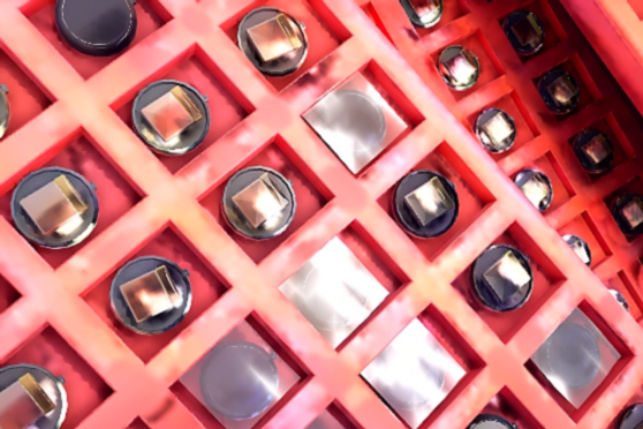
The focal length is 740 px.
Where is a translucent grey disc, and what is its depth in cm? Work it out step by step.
Position in the image: (562, 355)
Edge pixels: (552, 332), (601, 382)
Apparent size = √((601 - 552)² + (382 - 332)²) = 70 px
Physical size ≈ 4.7 cm
Depth = focal length × physical size / apparent size = 740 × 4.7 / 70 = 49.7 cm
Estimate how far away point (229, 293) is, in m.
0.417
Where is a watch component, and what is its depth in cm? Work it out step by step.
Position in the image: (51, 197)
Edge pixels: (32, 219), (76, 191)
Apparent size = √((76 - 32)² + (219 - 191)²) = 52 px
Physical size ≈ 2.7 cm
Depth = focal length × physical size / apparent size = 740 × 2.7 / 52 = 38.4 cm
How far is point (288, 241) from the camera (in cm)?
43.2
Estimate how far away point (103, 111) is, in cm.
41.0
